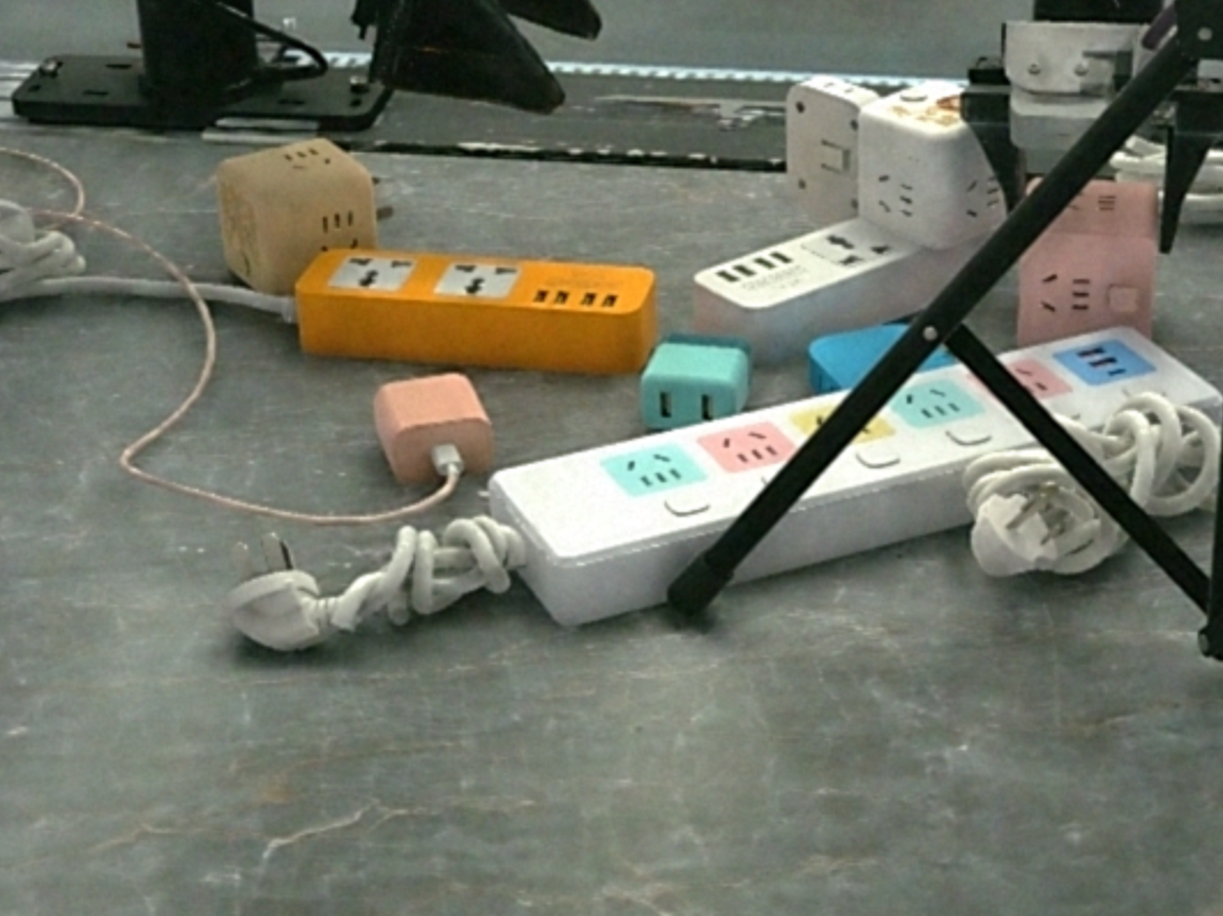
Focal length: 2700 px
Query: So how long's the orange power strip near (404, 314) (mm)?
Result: About 175 mm.
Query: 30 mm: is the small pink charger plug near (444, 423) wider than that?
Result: Yes.
